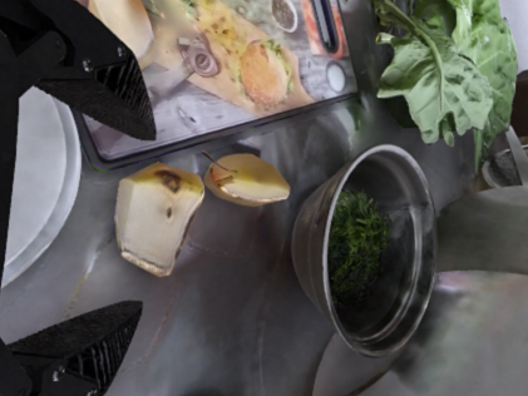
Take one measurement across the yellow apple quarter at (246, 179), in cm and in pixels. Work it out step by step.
Real size ≈ 6.8 cm
Edge pixels: (204, 176), (288, 183)
Size in pixels = √((288 − 204)² + (183 − 176)²) = 84 px
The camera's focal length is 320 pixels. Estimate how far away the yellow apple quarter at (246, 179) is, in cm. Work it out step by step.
Distance from the camera = focal length × real size / size in pixels = 320 × 6.8 / 84 = 25.9 cm
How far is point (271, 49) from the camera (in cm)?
29.9
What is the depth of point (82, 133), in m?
0.20
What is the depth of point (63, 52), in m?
0.10
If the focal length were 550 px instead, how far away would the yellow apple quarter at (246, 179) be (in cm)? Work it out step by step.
Distance from the camera = focal length × real size / size in pixels = 550 × 6.8 / 84 = 44.5 cm
